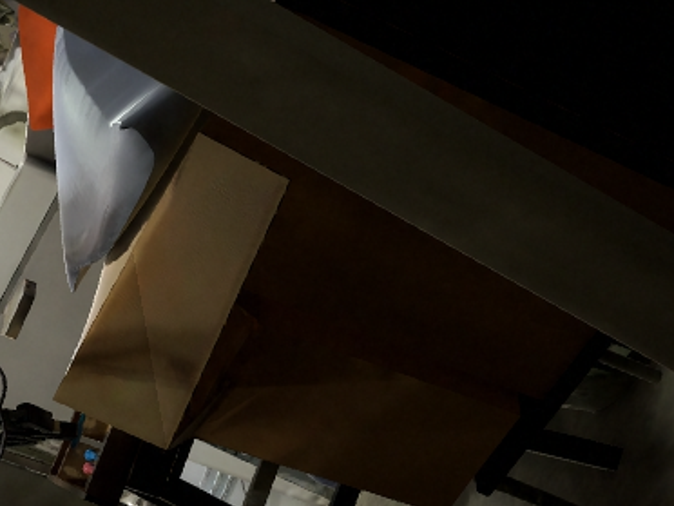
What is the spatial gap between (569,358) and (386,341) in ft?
0.688

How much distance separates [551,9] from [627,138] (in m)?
0.179

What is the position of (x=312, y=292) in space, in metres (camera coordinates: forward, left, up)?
(1.966, 0.026, -0.042)

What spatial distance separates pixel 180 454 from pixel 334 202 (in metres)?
0.730

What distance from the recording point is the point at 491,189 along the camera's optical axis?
1.618 m

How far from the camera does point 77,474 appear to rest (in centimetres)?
267.4

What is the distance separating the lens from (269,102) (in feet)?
5.250

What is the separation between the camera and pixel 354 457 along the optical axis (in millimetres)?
2073

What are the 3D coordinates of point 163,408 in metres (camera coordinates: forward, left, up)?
(1.945, 0.182, -0.164)

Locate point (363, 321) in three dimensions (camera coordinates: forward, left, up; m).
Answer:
(1.996, -0.028, -0.074)

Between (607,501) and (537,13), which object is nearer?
(537,13)

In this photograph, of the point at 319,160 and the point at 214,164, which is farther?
the point at 214,164

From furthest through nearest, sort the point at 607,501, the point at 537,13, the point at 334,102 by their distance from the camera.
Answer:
the point at 607,501 → the point at 537,13 → the point at 334,102

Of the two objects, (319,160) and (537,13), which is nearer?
(319,160)

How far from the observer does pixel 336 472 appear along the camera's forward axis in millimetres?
2084

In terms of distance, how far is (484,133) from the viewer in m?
1.639

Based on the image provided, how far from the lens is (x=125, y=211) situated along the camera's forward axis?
189.9 centimetres

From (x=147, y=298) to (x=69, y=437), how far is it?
0.621 m

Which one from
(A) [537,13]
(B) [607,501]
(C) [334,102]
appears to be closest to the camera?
(C) [334,102]

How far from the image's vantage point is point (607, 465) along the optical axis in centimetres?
270.7

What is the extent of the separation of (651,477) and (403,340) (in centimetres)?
73.9

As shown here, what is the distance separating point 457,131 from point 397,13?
258 mm

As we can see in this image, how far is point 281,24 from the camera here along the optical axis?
1.595 m
